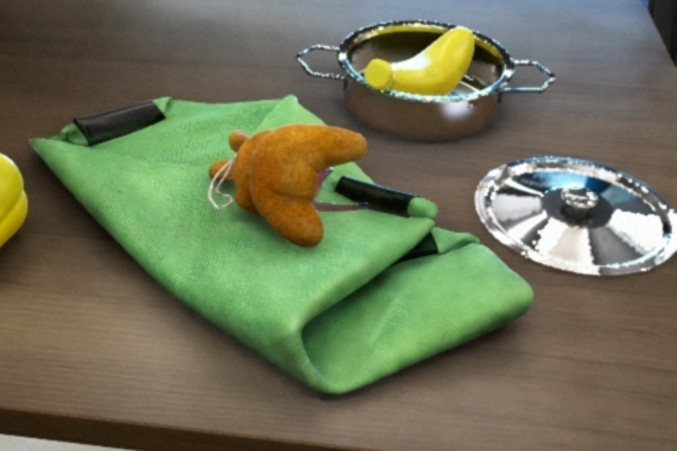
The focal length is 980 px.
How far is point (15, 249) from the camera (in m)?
0.457
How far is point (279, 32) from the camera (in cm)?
65.7
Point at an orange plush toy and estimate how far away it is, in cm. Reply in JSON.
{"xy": [295, 153], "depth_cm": 41.9}
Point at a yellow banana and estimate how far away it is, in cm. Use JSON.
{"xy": [447, 63], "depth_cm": 56.3}
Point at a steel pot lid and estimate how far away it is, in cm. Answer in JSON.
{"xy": [615, 233], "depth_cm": 46.8}
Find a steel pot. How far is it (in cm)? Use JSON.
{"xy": [471, 116], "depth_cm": 53.6}
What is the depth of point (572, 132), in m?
0.553
